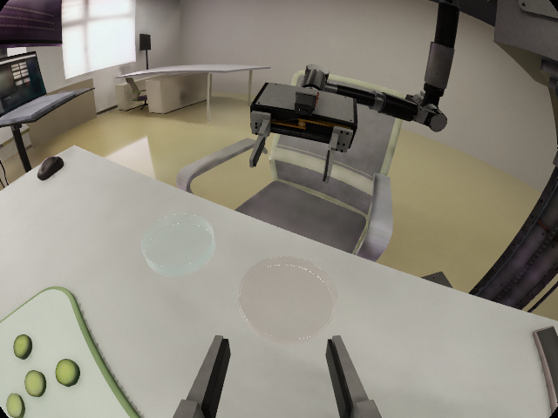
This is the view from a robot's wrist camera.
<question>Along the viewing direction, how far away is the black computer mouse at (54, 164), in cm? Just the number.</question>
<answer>41.1</answer>
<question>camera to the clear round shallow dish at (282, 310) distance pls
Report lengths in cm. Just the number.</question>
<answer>23.2</answer>
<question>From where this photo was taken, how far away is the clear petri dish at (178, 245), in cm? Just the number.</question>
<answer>29.0</answer>
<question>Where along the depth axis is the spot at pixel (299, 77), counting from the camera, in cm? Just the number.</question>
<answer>75.9</answer>
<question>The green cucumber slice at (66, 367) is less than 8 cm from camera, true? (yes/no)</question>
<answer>no</answer>
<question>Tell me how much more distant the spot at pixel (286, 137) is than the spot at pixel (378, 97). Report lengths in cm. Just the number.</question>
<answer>37.5</answer>
